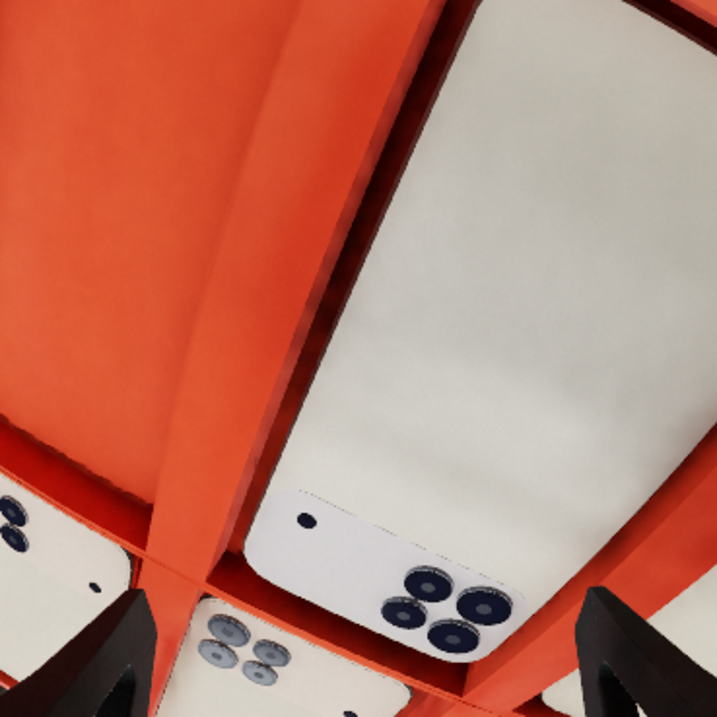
how about the phone at pixel (x=648, y=191), is it farther than 1.8 inches from the camera -> Yep
Which is nearer in depth, the spot at (x=459, y=59) or the spot at (x=543, y=640)? -> The spot at (x=459, y=59)
How far does the spot at (x=2, y=20) lie from the point of view of this shot, in inches? -> 4.7 inches
Quick one: the spot at (x=366, y=706) or the spot at (x=513, y=399), which is farther out from the camera? -> The spot at (x=366, y=706)
